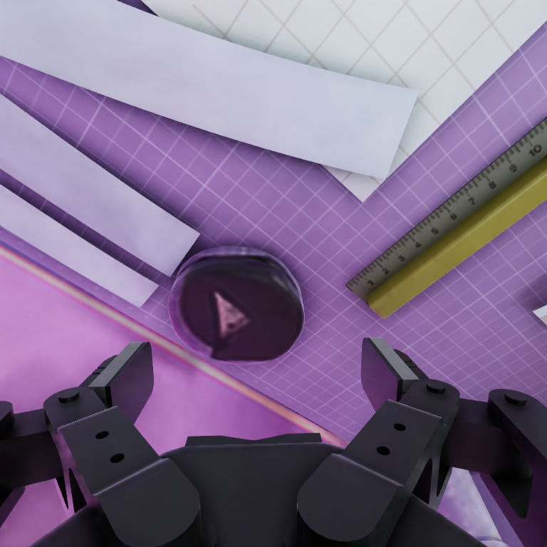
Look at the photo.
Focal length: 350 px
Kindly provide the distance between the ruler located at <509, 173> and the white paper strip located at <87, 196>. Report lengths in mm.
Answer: Estimated: 185 millimetres.
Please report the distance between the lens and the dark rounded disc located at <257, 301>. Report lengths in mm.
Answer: It's about 165 millimetres away.
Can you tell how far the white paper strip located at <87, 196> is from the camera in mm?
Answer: The camera is 153 millimetres from the white paper strip located at <87, 196>.
